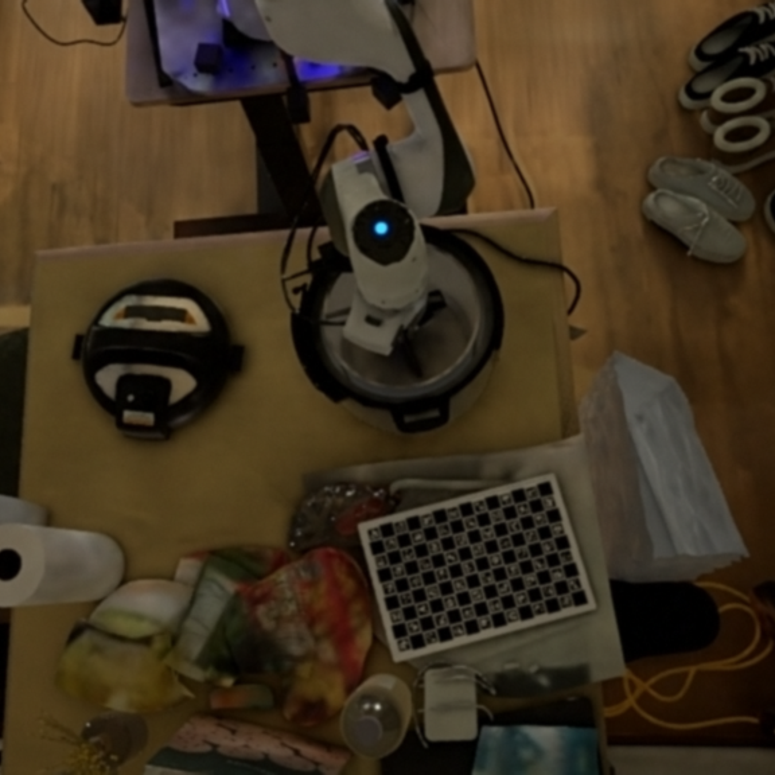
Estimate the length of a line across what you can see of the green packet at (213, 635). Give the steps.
Physical size ~ 17.6 cm
Endpoints: (196, 680), (241, 567)
Size in pixels = sqrt((241 - 196)**2 + (680 - 567)**2) = 122 px
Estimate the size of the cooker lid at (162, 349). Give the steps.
Physical size ~ 25.3 cm
Endpoints: (97, 402), (218, 305)
Size in pixels = sqrt((218 - 97)**2 + (402 - 305)**2) = 155 px
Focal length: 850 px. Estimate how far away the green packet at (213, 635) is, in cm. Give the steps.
Depth = focal length * physical size / size in pixels = 850 * 17.6 / 122 = 122.6 cm
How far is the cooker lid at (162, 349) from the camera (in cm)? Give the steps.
Depth = focal length * physical size / size in pixels = 850 * 25.3 / 155 = 138.7 cm
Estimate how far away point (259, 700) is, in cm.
124.7
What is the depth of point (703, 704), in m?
1.860
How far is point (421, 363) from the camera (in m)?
1.274
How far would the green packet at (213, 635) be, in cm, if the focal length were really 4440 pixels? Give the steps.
Depth = focal length * physical size / size in pixels = 4440 * 17.6 / 122 = 640.5 cm
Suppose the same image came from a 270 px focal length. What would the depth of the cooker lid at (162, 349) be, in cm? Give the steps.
Depth = focal length * physical size / size in pixels = 270 * 25.3 / 155 = 44.1 cm
